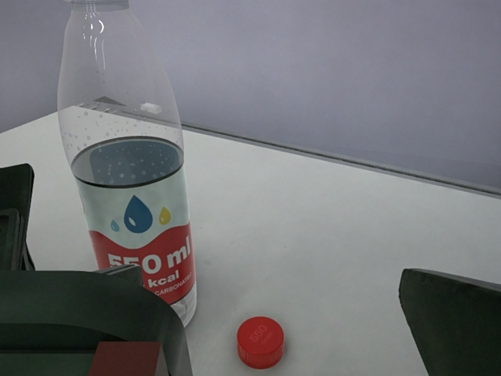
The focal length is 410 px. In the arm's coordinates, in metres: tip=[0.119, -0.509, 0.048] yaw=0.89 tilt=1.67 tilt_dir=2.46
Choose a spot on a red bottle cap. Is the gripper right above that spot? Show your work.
Red bottle cap: at (258, 348)
Where the gripper would land: below the image
Offset right in the image: about -0.003 m
Offset up in the image: about 0.066 m
Image right, in the arm's axes = (cos(yaw), sin(yaw)) = (cos(0.89), sin(0.89)) = (0.629, 0.777)
Image up, in the arm's axes = (-sin(yaw), cos(yaw)) = (-0.777, 0.629)
Move = offset right * image right + offset up * image up = -0.003 * (0.629, 0.777) + 0.066 * (-0.777, 0.629) = (-0.053, 0.039) m
Goal = tip + move = (0.119, -0.509) + (-0.053, 0.039) = (0.066, -0.470) m
Length of the move = sqrt((-0.053)^2 + 0.039^2) = 0.066 m
Lined up (within 0.02 m)? 0.066 >= 0.02, so no
